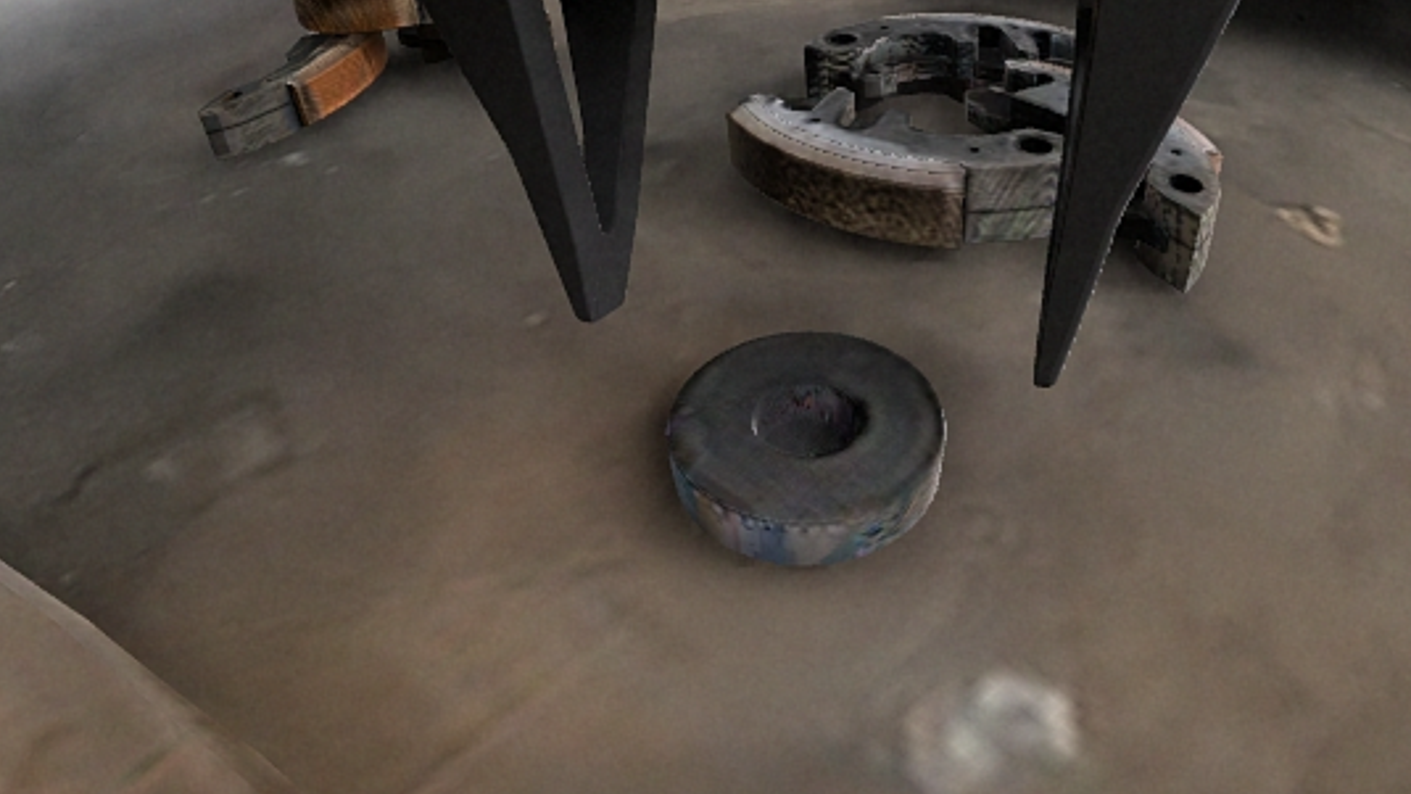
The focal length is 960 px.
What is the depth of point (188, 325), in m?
0.234
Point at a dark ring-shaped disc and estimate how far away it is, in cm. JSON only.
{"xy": [834, 433], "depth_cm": 16.5}
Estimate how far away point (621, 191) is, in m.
0.168
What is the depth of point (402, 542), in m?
0.166
